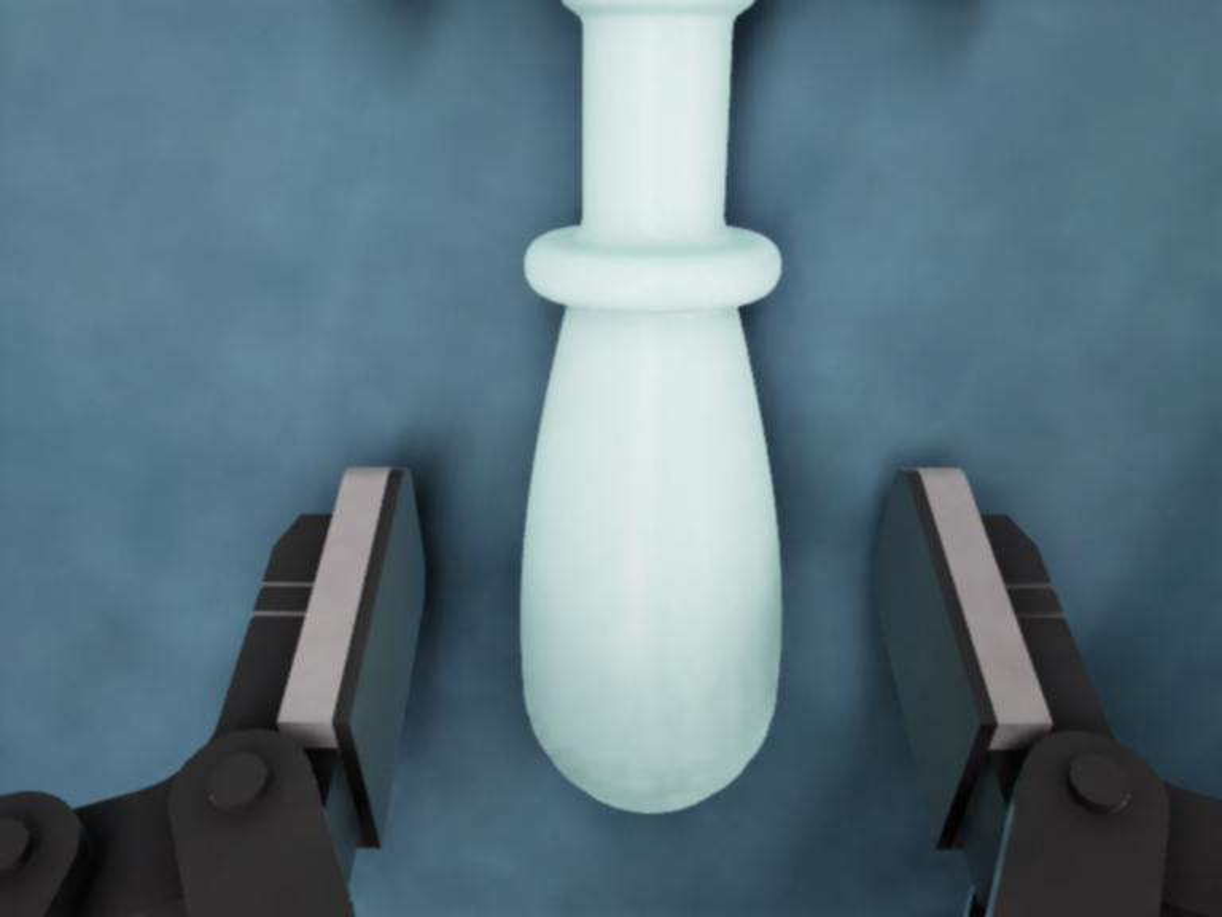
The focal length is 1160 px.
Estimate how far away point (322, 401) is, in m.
0.146
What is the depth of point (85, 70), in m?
0.134
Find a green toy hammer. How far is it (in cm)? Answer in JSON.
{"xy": [684, 429], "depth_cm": 11.7}
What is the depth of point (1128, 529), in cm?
15.2
